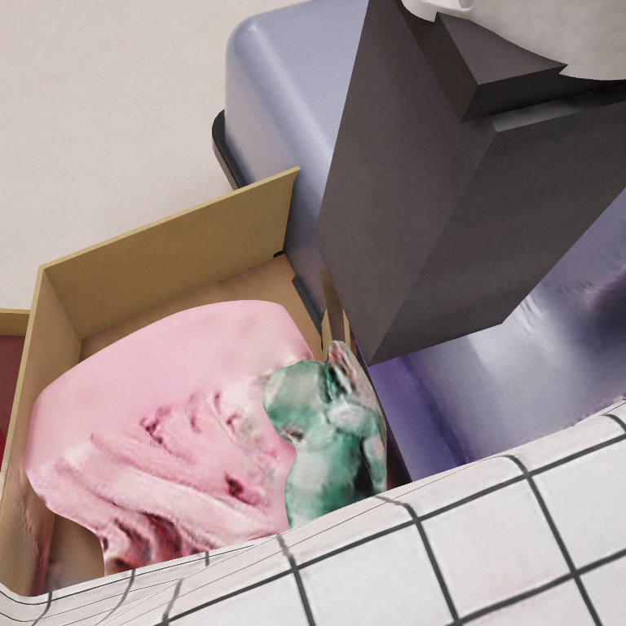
What's the camera depth reading for pixel (388, 122) (cm)? Tell me briefly.
It's 45.2 centimeters away.

I'd like the distance from the camera to pixel (359, 89). In cm, please. Tell me briefly.
Pixel (359, 89) sits about 48.2 centimeters away.

From the camera's point of view, how much farther is pixel (329, 176) than pixel (407, 63) (cm)? Tell me briefly.
Pixel (329, 176) sits 18.6 centimeters further back.

